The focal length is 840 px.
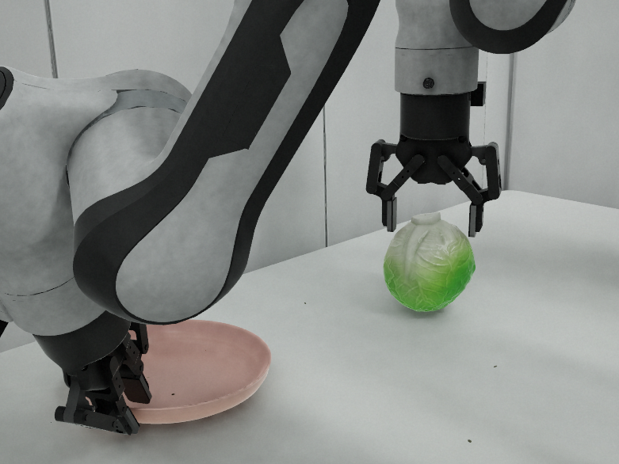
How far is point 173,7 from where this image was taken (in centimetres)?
98.8

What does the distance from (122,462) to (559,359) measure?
0.456 m

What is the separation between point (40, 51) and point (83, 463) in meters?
0.440

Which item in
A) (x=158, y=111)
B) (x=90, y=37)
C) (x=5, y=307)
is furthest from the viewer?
(x=90, y=37)

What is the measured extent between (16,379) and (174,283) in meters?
0.462

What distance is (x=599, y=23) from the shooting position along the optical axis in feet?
4.512

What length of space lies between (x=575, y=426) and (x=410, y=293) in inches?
10.40

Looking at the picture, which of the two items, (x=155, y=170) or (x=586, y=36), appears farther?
(x=586, y=36)

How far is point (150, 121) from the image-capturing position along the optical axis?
1.649ft

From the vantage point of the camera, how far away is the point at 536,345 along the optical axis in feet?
2.991

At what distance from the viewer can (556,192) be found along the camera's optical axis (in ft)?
4.897

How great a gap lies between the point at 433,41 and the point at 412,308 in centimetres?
30.0

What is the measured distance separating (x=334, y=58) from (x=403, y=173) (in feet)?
1.750

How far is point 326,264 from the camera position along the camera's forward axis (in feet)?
3.844

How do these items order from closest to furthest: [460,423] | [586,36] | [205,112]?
1. [205,112]
2. [460,423]
3. [586,36]

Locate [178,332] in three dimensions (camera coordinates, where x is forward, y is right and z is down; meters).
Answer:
(0.911, -0.143, 0.110)

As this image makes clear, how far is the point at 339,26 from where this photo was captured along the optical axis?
0.424m

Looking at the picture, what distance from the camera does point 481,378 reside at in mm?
838

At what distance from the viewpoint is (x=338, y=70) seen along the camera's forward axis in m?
0.438

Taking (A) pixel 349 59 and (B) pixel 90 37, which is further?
(B) pixel 90 37

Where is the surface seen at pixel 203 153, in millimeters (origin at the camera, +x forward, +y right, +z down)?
(433, -55, -40)

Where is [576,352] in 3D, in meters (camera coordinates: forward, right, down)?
(0.894, 0.276, 0.126)
